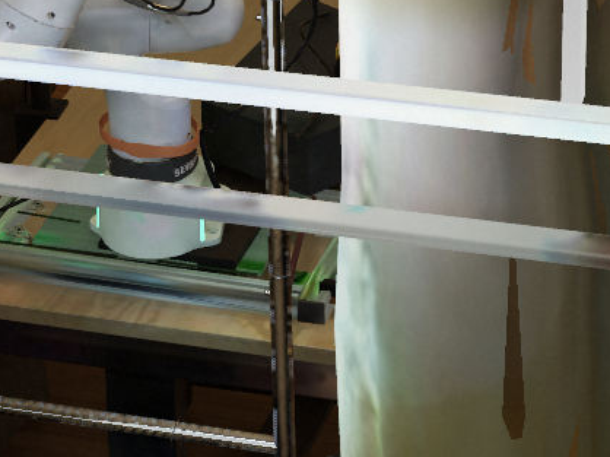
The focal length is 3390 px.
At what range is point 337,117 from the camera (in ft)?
15.455

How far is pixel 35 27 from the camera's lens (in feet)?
13.387

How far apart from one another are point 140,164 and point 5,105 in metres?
1.006

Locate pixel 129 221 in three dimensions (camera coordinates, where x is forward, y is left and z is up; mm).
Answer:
(4566, 237, 10)

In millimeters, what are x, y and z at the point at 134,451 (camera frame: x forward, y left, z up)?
(4662, 234, -308)

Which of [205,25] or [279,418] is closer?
[279,418]

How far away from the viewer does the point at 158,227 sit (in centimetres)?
456.1

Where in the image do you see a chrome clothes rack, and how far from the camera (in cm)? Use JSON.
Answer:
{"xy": [278, 256], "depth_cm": 385.9}

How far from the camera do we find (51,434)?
564.7cm

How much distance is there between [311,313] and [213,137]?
1.243ft

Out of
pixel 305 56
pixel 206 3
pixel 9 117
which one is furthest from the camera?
pixel 9 117

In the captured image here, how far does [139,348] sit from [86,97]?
683 mm

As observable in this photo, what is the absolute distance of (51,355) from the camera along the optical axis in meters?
4.601

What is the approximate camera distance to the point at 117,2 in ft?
14.491

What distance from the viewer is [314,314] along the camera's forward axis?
451.8 cm

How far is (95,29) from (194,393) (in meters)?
1.442

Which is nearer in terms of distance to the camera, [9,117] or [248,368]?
[248,368]

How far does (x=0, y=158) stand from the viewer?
5.545m
